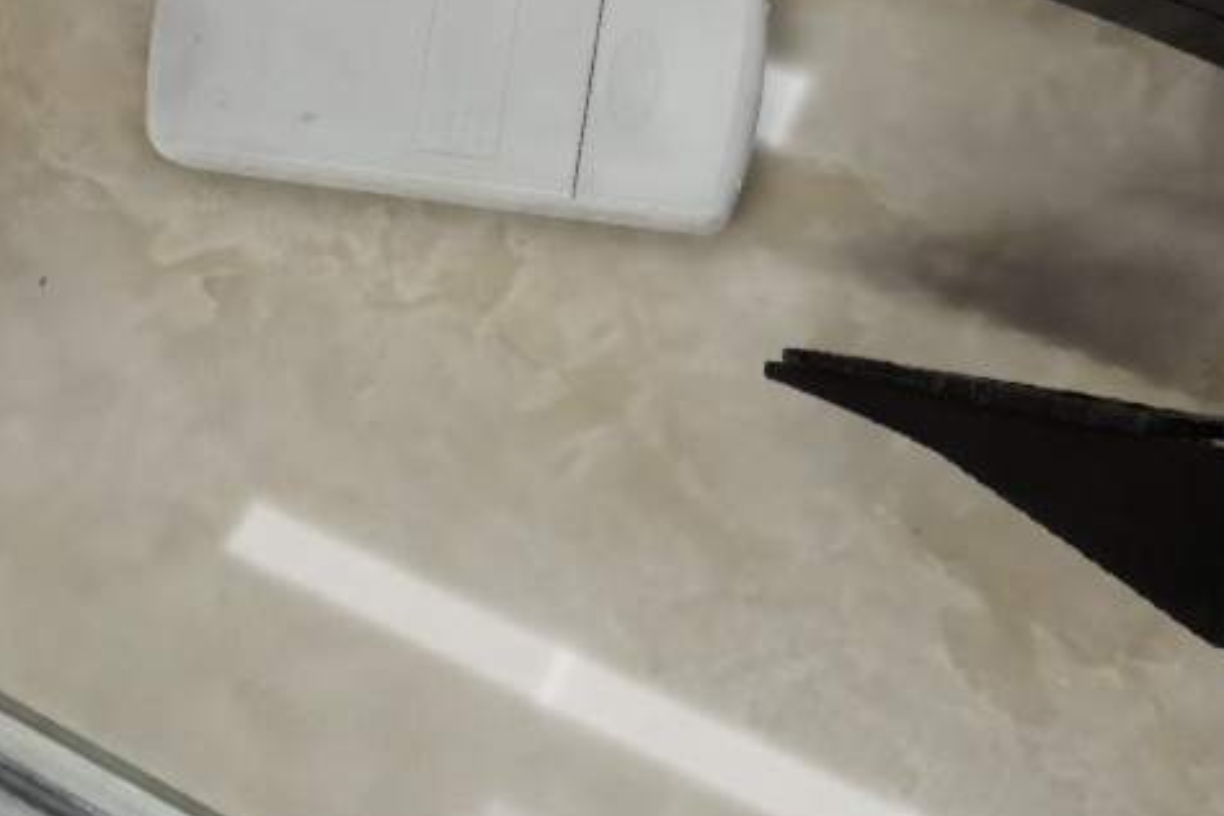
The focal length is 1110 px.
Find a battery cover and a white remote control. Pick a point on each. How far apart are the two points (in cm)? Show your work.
Battery cover: pixel (641, 143), depth ≈ 21.7 cm
White remote control: pixel (287, 29), depth ≈ 23.3 cm
Offset across the image ≈ 7.7 cm
Depth offset = 23.3 − 21.7 = 1.6 cm
Total distance = √(offset across the image² + depth offset²) = √(7.7² + 1.6²) = 7.9 cm
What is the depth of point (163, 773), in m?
0.26
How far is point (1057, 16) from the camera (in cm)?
21.8
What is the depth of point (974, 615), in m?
0.22
